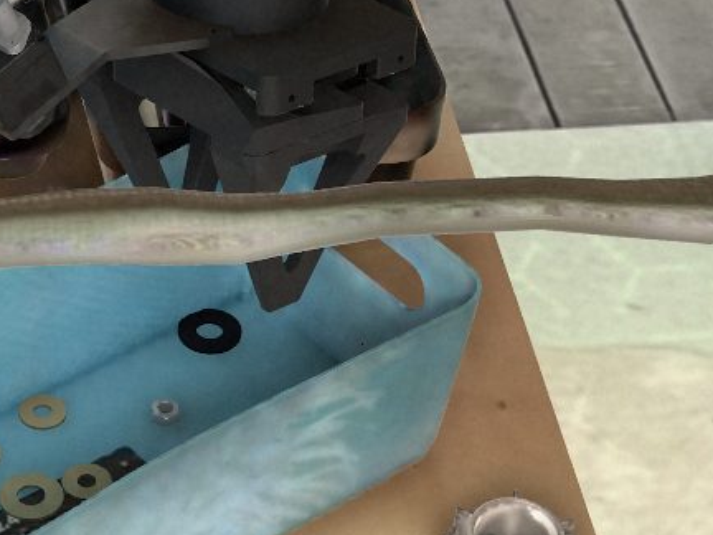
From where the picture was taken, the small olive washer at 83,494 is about 880 millimeters away.
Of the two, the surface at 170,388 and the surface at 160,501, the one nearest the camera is the surface at 160,501.
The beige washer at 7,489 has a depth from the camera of 878 millimeters.
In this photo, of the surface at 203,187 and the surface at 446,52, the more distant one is the surface at 446,52.
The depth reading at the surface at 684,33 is 2500 millimeters.
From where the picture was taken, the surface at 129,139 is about 823 millimeters away.
